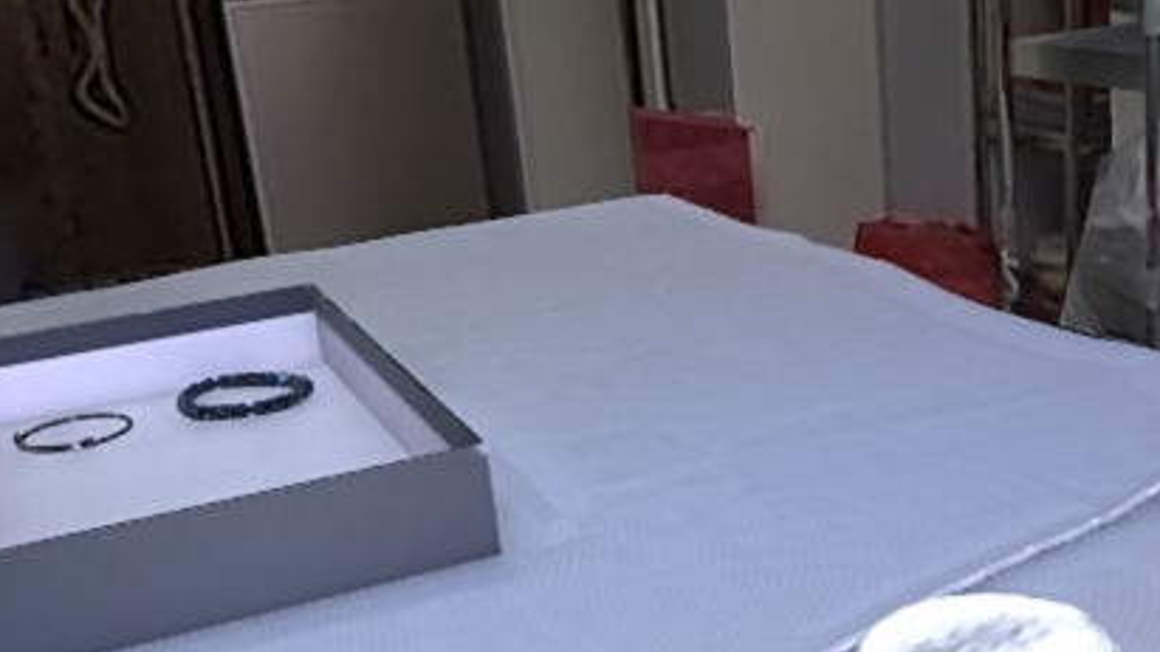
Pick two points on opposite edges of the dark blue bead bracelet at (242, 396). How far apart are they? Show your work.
Actual size ≈ 6.3 cm
Endpoints: (178, 396), (307, 396)
Size in the image = 307 − 178 = 129 px
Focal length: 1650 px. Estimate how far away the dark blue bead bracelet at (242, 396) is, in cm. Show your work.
Depth = focal length × actual size / size in the image = 1650 × 6.3 / 129 = 80.6 cm
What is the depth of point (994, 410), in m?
0.71
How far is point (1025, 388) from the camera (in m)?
0.73
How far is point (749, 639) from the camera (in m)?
0.52
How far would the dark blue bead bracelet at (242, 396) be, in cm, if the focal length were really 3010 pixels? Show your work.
Depth = focal length × actual size / size in the image = 3010 × 6.3 / 129 = 147.0 cm
